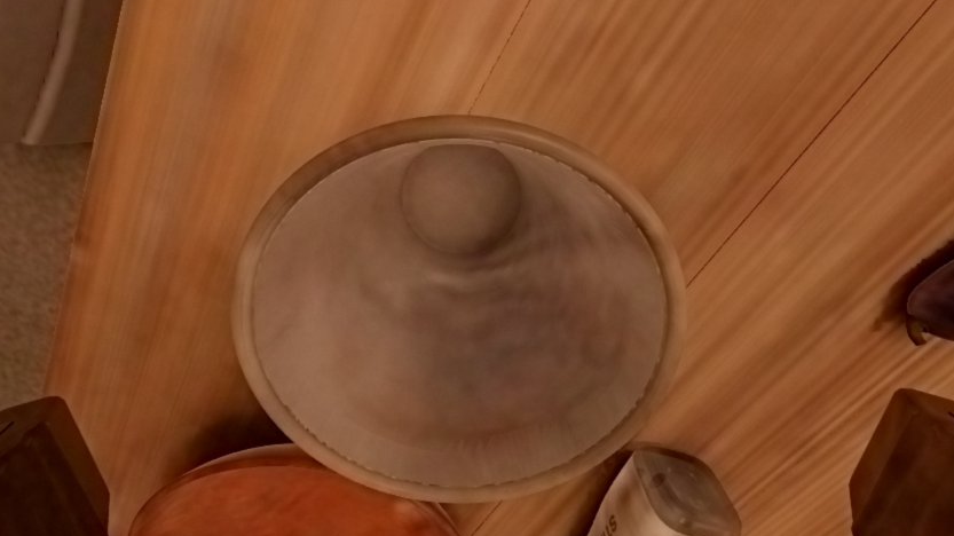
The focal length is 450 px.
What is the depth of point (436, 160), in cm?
21.1
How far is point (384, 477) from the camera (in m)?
0.126
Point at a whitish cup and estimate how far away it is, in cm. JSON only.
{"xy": [405, 272], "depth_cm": 19.7}
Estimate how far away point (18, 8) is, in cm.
40.2
